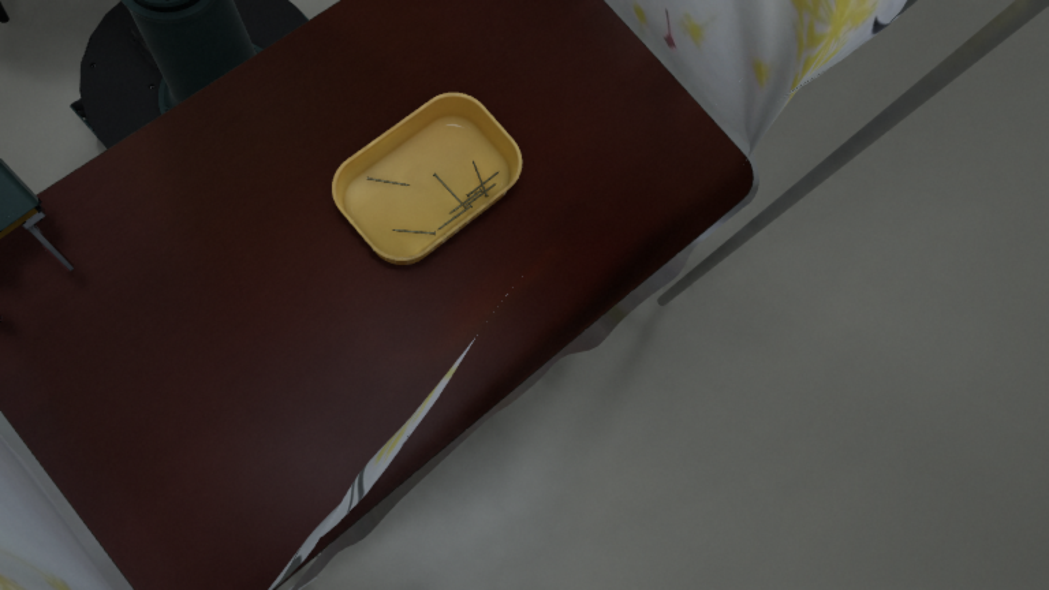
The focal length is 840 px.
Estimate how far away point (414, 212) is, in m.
1.16
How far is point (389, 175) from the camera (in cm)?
117.0
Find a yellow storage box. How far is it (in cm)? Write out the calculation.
Position in the image: (448, 149)
Endpoints: (356, 230), (498, 121)
Apparent span = √((498 - 356)² + (230 - 121)²) = 179 px
Physical span ≈ 24.5 cm
Depth = focal length · physical span / apparent span = 840 · 24.5 / 179 = 115.0 cm
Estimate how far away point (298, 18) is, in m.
1.73
